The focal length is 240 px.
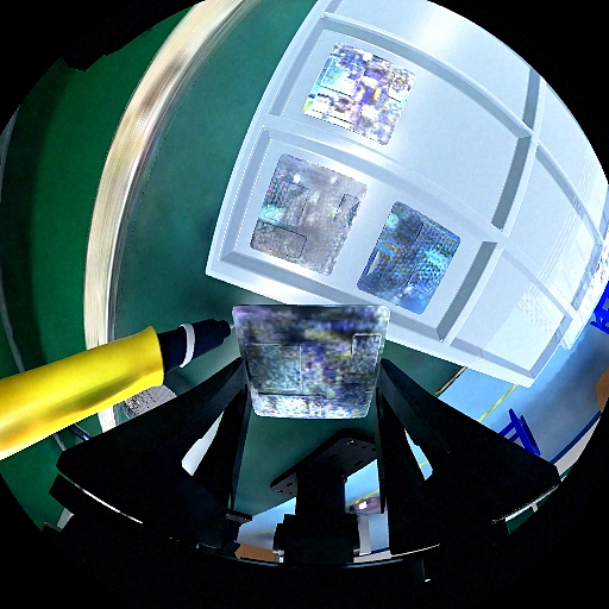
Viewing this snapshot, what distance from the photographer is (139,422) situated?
0.146 feet

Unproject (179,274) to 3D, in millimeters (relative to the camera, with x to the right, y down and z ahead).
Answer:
(-100, -24, 172)

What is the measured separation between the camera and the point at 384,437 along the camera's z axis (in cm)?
7.9

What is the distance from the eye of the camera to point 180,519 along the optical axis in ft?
0.124

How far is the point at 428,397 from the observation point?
6.1cm

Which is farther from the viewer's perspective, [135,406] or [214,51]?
[135,406]

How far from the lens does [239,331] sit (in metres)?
0.090

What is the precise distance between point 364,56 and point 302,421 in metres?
0.323

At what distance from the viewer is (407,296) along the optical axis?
6.39 inches

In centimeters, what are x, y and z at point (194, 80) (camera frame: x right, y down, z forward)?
(-8.0, -16.4, 10.7)

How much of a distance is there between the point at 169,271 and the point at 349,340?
0.511 feet

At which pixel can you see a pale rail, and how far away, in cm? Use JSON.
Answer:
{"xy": [111, 189], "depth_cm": 13.7}

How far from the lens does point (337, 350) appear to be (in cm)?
9.2

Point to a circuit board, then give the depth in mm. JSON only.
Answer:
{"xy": [302, 343], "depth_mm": 91}

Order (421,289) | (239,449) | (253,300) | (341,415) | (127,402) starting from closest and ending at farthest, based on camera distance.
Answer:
(239,449) → (341,415) → (421,289) → (253,300) → (127,402)

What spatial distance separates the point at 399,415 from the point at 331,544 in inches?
8.23

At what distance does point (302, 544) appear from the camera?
147mm

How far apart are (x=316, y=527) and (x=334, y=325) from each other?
0.757 feet

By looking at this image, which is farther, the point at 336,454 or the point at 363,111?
the point at 336,454
